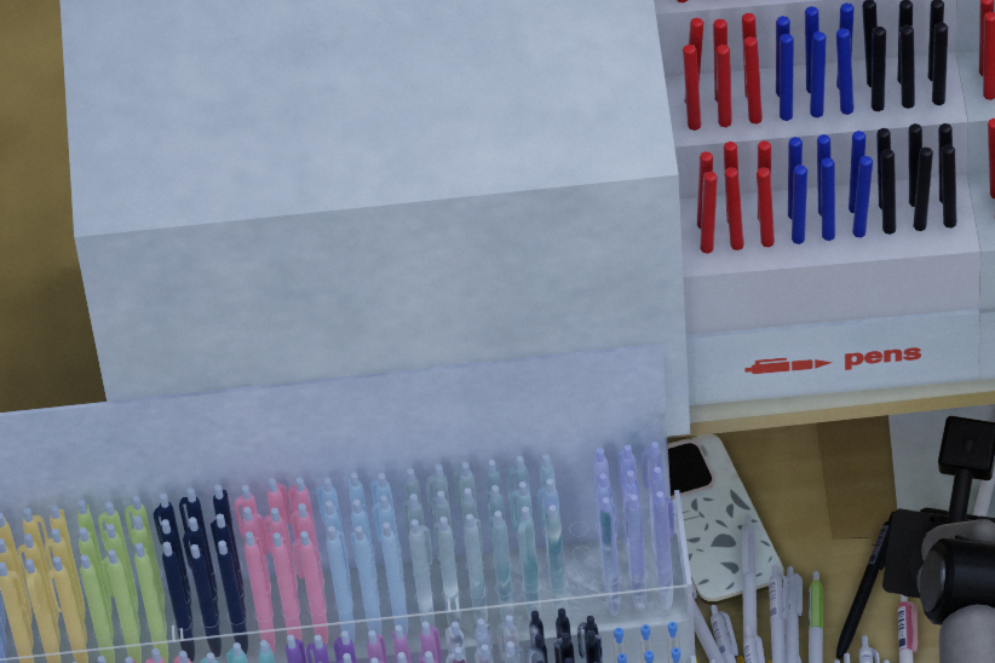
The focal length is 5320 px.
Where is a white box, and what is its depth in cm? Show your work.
Pixel: (420, 197)
Edge pixels: (72, 221), (678, 184)
Span in the image = √((678 − 72)² + (221 − 184)²) = 607 px
True span ≈ 41.6 cm
Distance from the camera = focal length × true span ÷ span in the image = 5320 × 41.6 ÷ 607 = 364.6 cm
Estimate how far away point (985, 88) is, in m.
3.80
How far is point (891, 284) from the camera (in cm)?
383.2
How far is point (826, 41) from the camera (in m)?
3.74
